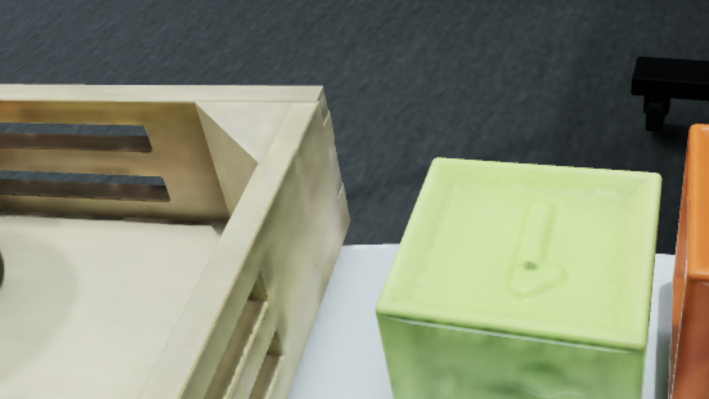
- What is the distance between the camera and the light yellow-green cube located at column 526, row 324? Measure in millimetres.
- 172 mm.
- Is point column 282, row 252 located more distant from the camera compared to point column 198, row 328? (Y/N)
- Y.
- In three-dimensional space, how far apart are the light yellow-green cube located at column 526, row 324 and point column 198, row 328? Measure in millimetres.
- 68 mm.
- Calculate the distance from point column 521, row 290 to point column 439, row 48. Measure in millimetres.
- 1675 mm.
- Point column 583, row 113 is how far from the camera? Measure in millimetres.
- 1567 mm.
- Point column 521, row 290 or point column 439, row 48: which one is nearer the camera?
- Point column 521, row 290.
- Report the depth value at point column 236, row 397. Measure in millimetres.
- 199 mm.
